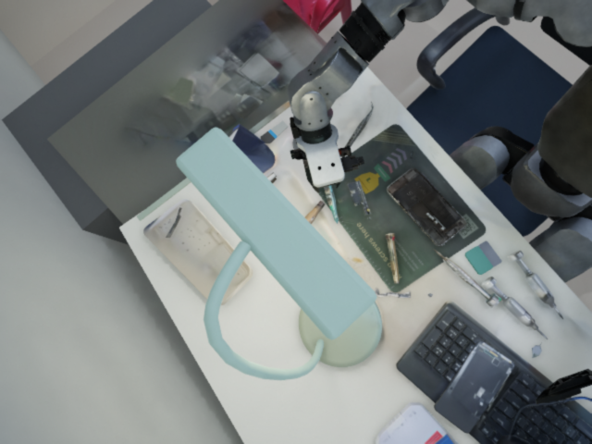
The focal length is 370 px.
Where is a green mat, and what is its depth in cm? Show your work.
Pixel: (419, 257)
Edge pixels: (357, 149), (441, 263)
Apparent size = √((441 − 357)² + (263 − 149)²) = 142 px
Physical size ≈ 26.0 cm
Depth = focal length × physical size / apparent size = 370 × 26.0 / 142 = 67.7 cm
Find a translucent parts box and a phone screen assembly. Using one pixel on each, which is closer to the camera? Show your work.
Translucent parts box: pixel (203, 258), depth ≈ 65.5 cm
Phone screen assembly: pixel (478, 376), depth ≈ 57.4 cm
Compare the depths: 57.4 < 65.5
Answer: phone screen assembly
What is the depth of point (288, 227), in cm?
31.8
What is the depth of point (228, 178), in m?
0.334
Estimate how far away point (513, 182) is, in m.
0.690
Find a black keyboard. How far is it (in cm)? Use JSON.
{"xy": [452, 326], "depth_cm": 60.4}
